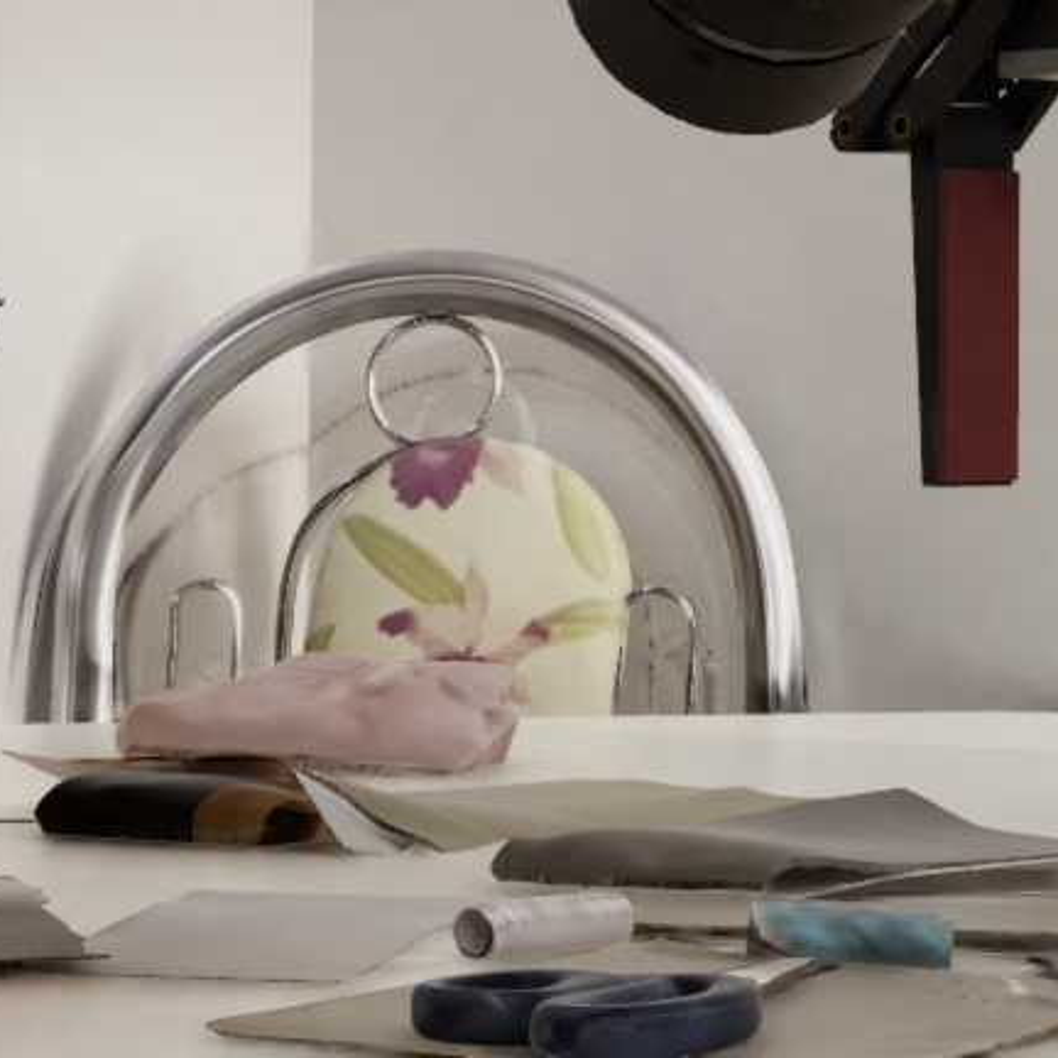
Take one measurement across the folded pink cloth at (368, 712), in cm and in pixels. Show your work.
True size ≈ 14.7 cm
Edge pixels: (130, 706), (516, 716)
Apparent size = √((516 − 130)² + (716 − 706)²) = 386 px
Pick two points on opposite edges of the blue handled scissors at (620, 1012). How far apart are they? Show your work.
True size ≈ 8.0 cm
Edge pixels: (411, 1021), (761, 1006)
Apparent size = √((761 − 411)² + (1021 − 1006)²) = 350 px
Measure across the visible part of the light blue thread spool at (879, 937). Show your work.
True size ≈ 5.3 cm
Edge pixels: (748, 928), (952, 942)
Apparent size = √((952 − 748)² + (942 − 928)²) = 204 px
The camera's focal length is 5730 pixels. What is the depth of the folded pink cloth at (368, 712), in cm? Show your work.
Distance = focal length × true size ÷ apparent size = 5730 × 14.7 ÷ 386 = 218.2 cm
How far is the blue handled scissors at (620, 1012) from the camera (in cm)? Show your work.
Distance = focal length × true size ÷ apparent size = 5730 × 8.0 ÷ 350 = 131.0 cm
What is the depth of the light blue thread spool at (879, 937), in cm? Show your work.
Distance = focal length × true size ÷ apparent size = 5730 × 5.3 ÷ 204 = 148.9 cm
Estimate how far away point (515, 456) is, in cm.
256.7
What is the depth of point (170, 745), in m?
2.16
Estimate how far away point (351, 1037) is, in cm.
131.3
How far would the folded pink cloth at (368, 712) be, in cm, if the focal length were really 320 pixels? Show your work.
Distance = focal length × true size ÷ apparent size = 320 × 14.7 ÷ 386 = 12.2 cm
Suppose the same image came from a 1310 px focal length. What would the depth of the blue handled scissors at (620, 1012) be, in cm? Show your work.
Distance = focal length × true size ÷ apparent size = 1310 × 8.0 ÷ 350 = 29.9 cm
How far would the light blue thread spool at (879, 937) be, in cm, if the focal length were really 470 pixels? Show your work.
Distance = focal length × true size ÷ apparent size = 470 × 5.3 ÷ 204 = 12.2 cm
